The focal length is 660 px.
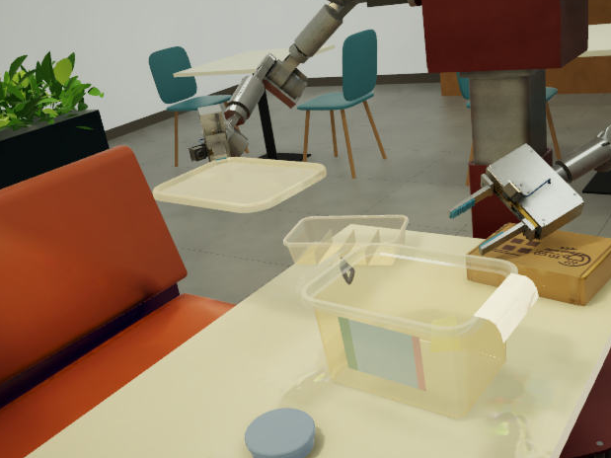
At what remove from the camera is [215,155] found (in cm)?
121.2

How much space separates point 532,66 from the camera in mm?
1212

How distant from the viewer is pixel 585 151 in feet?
3.60

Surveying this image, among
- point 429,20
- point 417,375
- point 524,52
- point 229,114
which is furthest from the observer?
point 229,114

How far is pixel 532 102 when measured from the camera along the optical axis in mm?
1292

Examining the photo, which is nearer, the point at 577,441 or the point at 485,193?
the point at 485,193

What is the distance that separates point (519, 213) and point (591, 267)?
14.4cm

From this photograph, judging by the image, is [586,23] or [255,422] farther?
[586,23]

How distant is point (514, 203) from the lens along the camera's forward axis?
3.553 feet

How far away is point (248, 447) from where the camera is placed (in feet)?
2.62

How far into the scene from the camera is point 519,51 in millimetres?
1215

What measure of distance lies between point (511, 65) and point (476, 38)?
0.09 metres

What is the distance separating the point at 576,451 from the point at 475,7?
0.89 meters

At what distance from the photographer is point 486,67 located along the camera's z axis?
1.26m

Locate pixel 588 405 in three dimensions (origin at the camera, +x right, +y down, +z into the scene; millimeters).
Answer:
(613, 381, 1439)

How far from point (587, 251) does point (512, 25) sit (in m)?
0.43

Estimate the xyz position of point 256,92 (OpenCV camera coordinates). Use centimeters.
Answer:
(-11.6, -32.2, 156.7)
